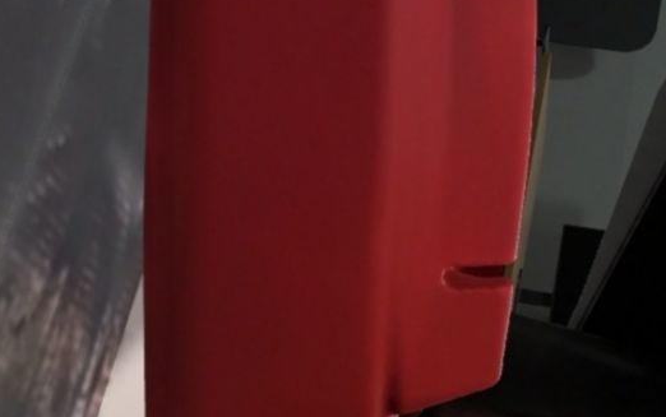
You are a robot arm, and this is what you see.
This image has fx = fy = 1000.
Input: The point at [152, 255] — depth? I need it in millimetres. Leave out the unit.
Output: 123
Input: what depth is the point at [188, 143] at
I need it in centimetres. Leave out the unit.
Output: 11.7
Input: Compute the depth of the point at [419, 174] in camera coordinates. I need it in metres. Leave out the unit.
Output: 0.121
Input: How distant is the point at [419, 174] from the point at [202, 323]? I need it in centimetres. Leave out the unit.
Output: 3.3
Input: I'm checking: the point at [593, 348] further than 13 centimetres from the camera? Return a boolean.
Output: True
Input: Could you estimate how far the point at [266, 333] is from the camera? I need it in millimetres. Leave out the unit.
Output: 125
